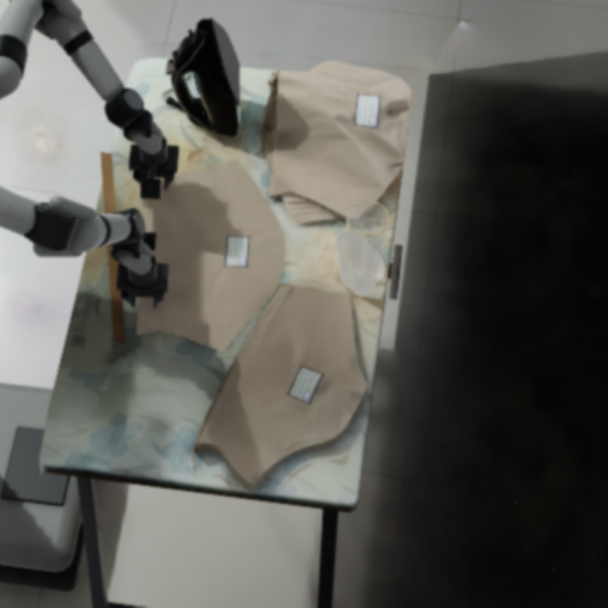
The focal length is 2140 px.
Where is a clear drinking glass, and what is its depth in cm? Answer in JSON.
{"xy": [362, 218], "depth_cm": 441.7}
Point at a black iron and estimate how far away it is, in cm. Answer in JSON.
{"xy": [213, 78], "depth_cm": 448.6}
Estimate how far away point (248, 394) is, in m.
4.197
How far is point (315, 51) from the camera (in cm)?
599.8
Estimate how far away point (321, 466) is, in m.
4.136
